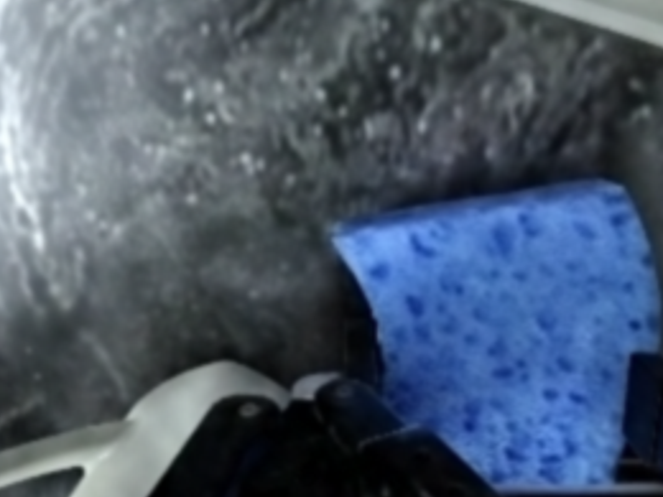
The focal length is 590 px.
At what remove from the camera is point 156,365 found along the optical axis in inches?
7.34

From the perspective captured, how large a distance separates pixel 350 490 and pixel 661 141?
0.112 m

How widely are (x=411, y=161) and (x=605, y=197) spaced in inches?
1.84

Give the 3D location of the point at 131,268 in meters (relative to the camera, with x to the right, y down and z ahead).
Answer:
(-0.057, 0.006, 0.168)

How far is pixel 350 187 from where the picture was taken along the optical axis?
0.153m

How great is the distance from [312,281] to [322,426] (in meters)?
0.059

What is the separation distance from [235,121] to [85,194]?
4.6 cm

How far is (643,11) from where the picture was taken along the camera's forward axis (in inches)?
9.37

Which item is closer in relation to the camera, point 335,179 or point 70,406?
point 335,179

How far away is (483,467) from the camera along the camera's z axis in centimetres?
14.8

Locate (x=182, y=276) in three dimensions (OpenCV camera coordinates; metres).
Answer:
(-0.042, 0.008, 0.169)

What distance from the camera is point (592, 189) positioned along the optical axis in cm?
13.1

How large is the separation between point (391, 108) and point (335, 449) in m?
0.080

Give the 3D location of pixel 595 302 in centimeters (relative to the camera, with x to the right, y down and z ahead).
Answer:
(6.2, 1.2, 13.5)

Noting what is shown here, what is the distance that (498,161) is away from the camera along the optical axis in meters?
0.148

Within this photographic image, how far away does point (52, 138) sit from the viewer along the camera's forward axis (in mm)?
149

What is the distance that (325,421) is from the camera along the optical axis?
0.113m

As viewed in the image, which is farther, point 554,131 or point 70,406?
point 70,406

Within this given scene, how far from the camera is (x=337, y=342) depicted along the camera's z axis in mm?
180

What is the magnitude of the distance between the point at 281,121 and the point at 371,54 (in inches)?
1.06
